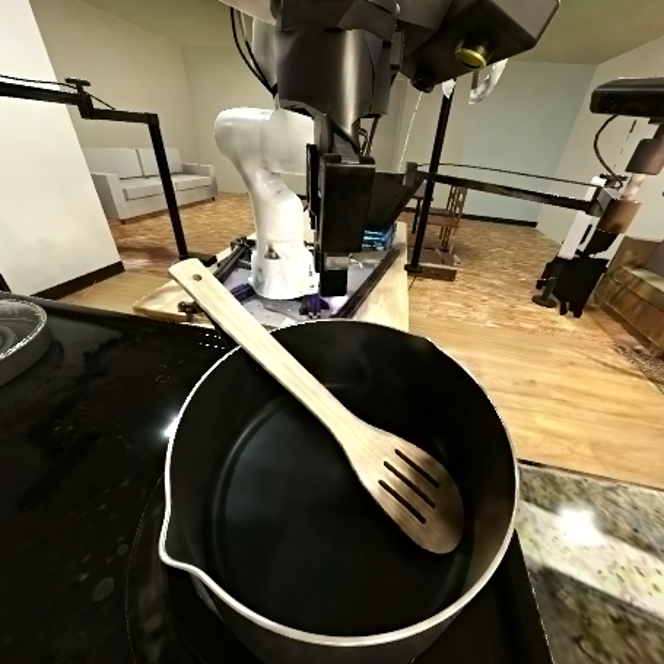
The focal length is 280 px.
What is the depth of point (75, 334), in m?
0.383
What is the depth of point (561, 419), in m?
1.461
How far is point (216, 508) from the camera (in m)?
0.202
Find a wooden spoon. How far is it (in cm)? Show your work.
Position in the image: (364, 456)
Opposite edges: (184, 259), (461, 537)
Apparent span = sqrt((461 - 184)^2 + (537 - 259)^2) = 392 px
True span ≈ 29.9 cm
Depth = focal length * true span / apparent span = 280 * 29.9 / 392 = 21.4 cm
